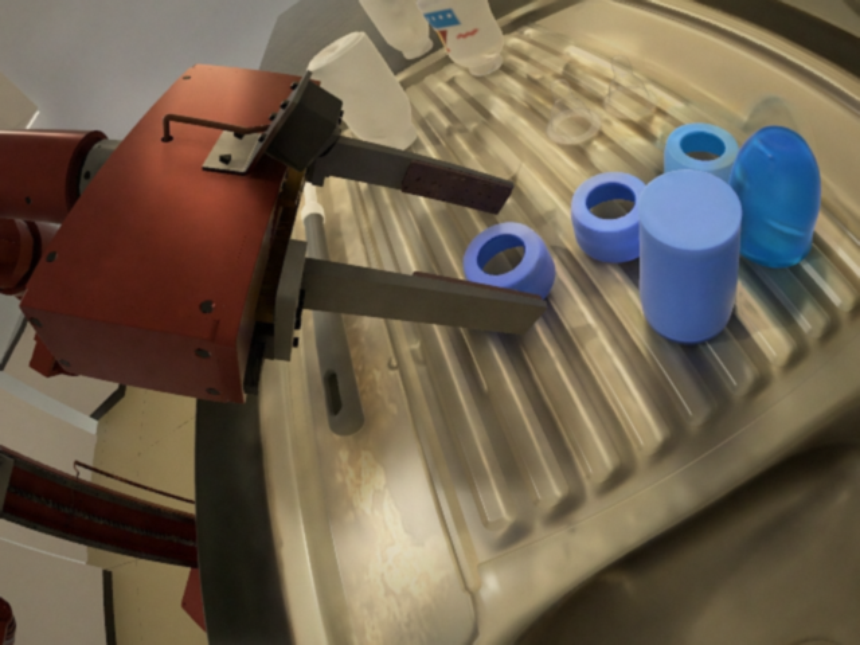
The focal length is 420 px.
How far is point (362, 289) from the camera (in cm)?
14.5
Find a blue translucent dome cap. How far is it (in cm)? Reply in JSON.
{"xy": [769, 176], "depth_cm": 12.0}
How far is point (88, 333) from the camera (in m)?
0.10
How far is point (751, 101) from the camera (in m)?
0.19
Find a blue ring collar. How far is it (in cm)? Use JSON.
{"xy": [540, 266], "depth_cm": 18.7}
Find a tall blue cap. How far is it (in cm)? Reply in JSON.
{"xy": [687, 246], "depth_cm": 11.1}
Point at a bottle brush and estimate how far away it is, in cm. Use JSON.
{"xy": [336, 354], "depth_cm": 22.4}
